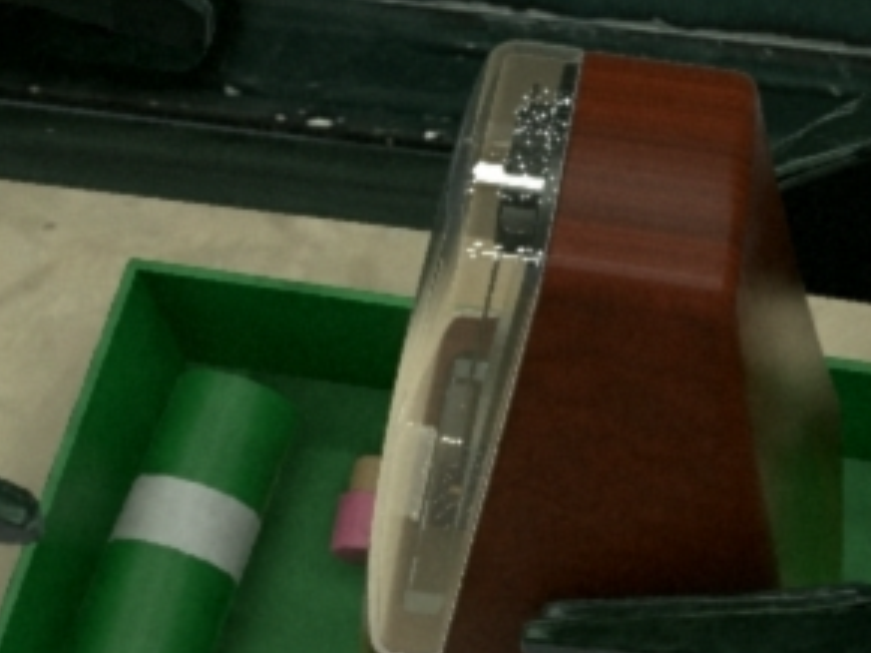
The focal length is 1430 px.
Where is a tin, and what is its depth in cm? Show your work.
Position in the image: (169, 576)
Endpoints: (122, 509), (246, 563)
Apparent size = sqrt((246 - 122)^2 + (563 - 509)^2) = 135 px
Actual size ≈ 4.0 cm
Depth = focal length * actual size / apparent size = 1430 * 4.0 / 135 = 42.4 cm
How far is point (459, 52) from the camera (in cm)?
56.6
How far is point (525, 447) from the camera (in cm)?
21.0
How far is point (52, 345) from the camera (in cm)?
50.2
